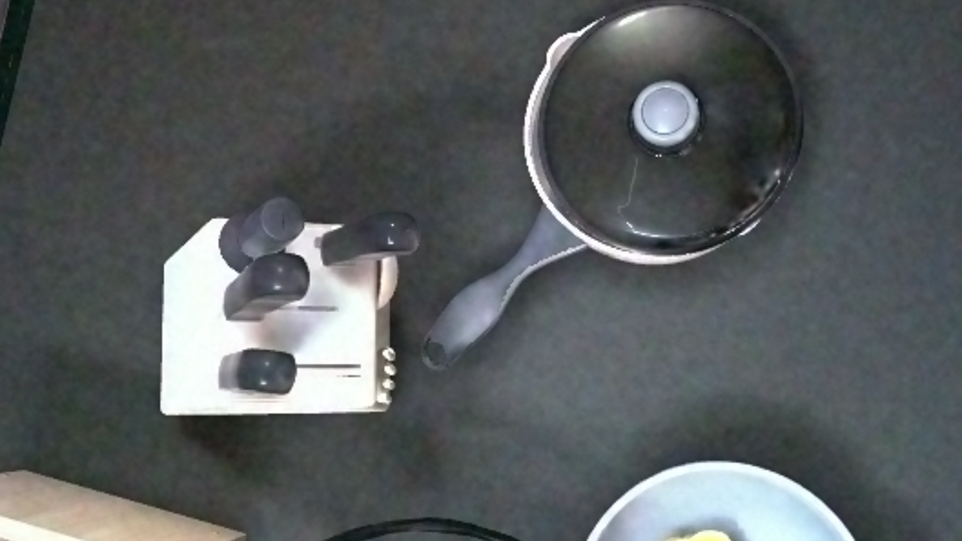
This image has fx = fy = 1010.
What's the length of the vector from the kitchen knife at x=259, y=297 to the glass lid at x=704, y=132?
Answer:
0.210 metres
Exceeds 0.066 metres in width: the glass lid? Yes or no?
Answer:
yes
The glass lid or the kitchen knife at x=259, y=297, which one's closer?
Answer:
the kitchen knife
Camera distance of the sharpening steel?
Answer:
0.324 metres
